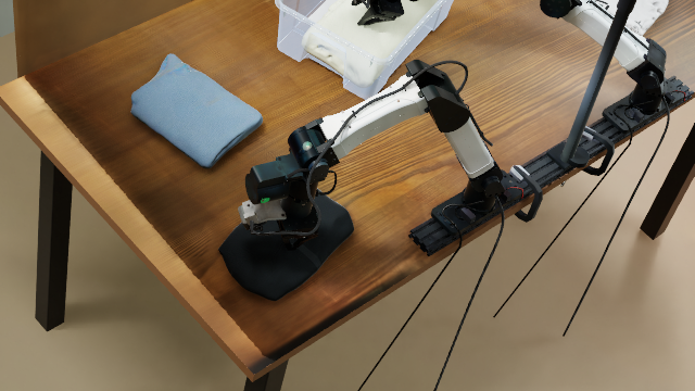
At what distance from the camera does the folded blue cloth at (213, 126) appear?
2.98m.
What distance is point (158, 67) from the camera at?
Roughly 3.12m from the viewpoint.
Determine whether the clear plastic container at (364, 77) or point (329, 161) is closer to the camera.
Point (329, 161) is nearer.
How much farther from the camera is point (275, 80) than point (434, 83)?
Something like 0.49m.
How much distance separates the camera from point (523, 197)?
Its depth is about 3.06m.
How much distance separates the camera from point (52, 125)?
2.97m from the camera.
